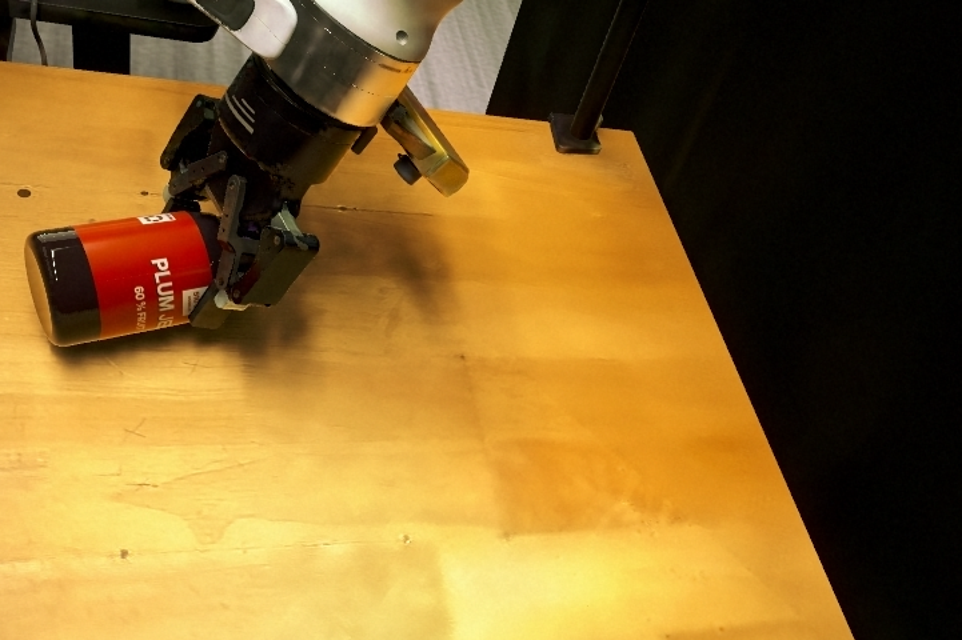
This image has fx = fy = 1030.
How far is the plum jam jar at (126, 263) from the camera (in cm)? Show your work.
True size: about 7.1 cm
Opposite edges: (120, 218), (136, 333)
Size in the image = sqrt((136 - 120)^2 + (333 - 218)^2) = 116 px
Depth = focal length * true size / size in the image = 1030 * 7.1 / 116 = 63.0 cm
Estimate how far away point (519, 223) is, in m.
0.869
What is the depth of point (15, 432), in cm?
60.3
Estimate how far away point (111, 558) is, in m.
0.573
